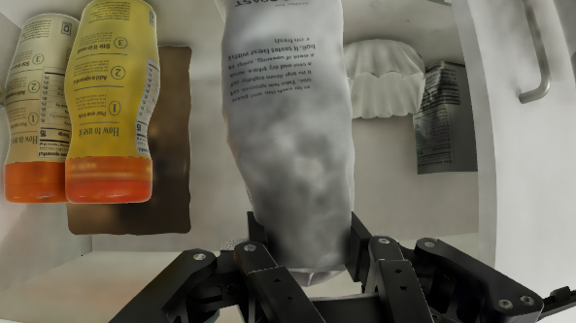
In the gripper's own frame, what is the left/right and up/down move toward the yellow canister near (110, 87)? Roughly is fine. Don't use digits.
Left thirteen centimetres / up seven centimetres

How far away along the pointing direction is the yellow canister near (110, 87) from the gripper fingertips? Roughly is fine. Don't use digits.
Eight centimetres

